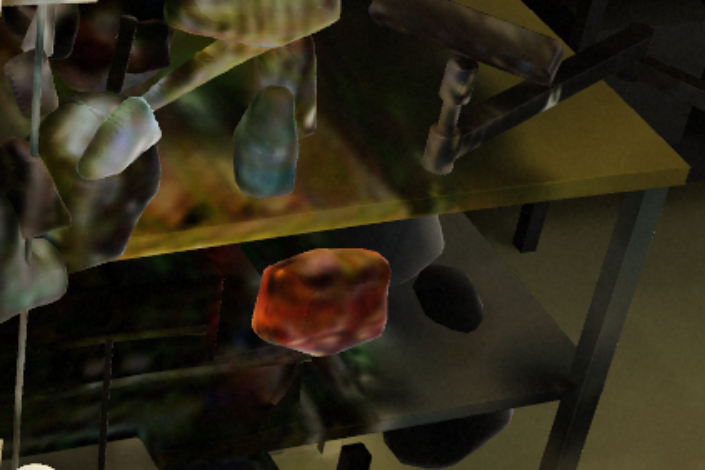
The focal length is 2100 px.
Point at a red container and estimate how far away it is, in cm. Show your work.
Position in the image: (305, 300)
Endpoints: (258, 294), (386, 307)
Size in the image = sqrt((386 - 258)^2 + (307 - 294)^2) = 129 px
True size: about 14.3 cm
Distance from the camera = focal length * true size / size in the image = 2100 * 14.3 / 129 = 232.8 cm
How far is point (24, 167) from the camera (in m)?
1.973
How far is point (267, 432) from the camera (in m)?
2.596
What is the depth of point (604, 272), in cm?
267.2
